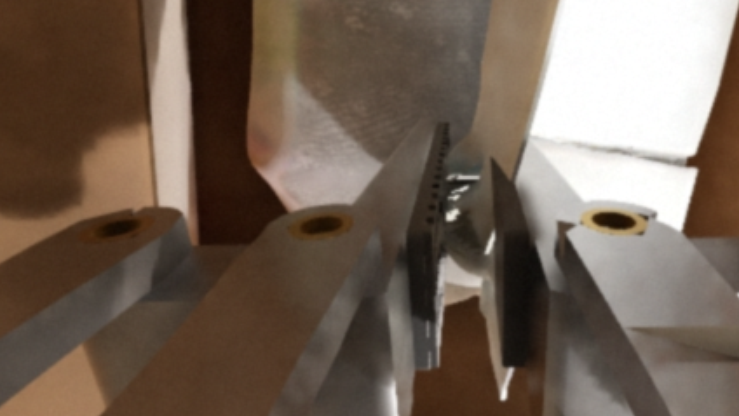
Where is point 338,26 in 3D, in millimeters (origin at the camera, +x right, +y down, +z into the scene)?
(-7, -51, 128)

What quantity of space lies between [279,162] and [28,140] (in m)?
0.080

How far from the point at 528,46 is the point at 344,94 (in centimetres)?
7.6

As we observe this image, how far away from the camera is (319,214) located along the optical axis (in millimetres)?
47

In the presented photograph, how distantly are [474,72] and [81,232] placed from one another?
0.341 ft

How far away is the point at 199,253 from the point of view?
53 millimetres

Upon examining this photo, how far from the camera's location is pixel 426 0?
0.120 metres

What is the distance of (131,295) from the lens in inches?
1.71

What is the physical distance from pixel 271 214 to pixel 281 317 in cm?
22.1

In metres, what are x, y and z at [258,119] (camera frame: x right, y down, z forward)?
(-0.034, -0.030, 0.159)

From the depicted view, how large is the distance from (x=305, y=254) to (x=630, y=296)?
25 mm

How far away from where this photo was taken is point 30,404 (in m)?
0.087

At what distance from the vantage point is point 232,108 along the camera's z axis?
226mm

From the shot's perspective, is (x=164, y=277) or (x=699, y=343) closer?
(x=699, y=343)

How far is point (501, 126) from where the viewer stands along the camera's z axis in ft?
0.250

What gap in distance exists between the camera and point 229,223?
245mm

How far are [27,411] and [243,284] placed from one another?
0.235 feet

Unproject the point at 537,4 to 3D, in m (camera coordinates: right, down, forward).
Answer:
(0.027, -0.032, 0.065)

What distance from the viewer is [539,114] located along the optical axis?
0.400ft
